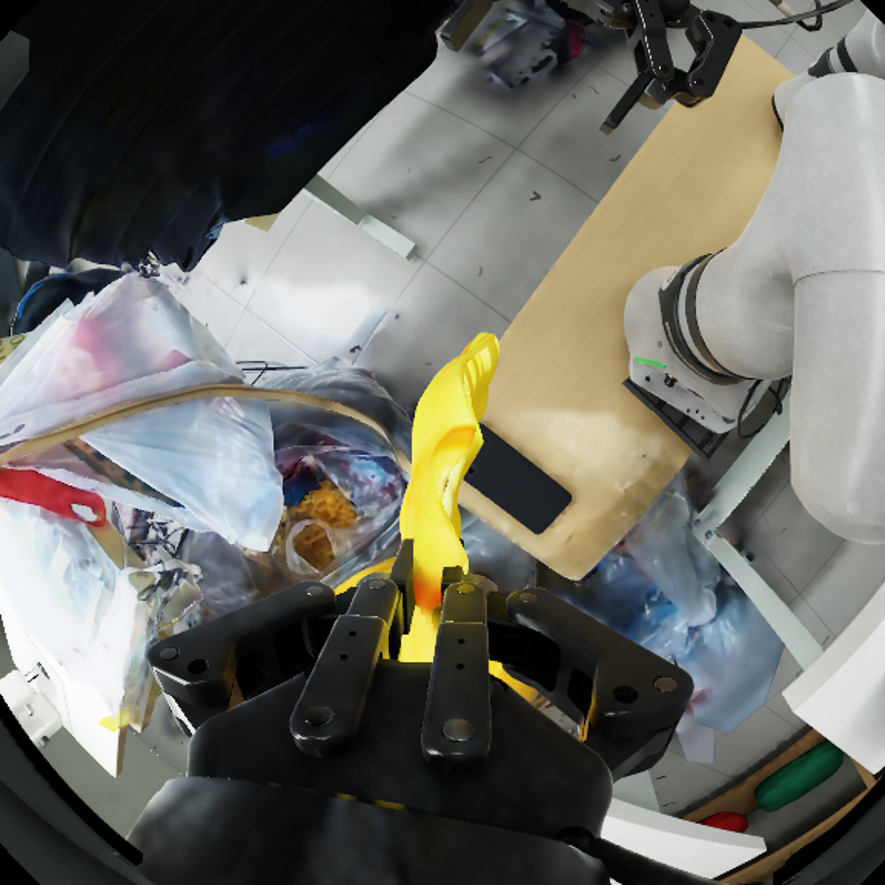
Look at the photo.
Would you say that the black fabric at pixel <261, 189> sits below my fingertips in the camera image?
No.
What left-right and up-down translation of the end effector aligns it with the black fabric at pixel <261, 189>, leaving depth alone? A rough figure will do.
I'd say 15 cm to the left and 22 cm up.
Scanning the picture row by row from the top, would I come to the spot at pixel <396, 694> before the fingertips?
No.
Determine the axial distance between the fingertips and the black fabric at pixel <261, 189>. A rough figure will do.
I'd say 13 cm.
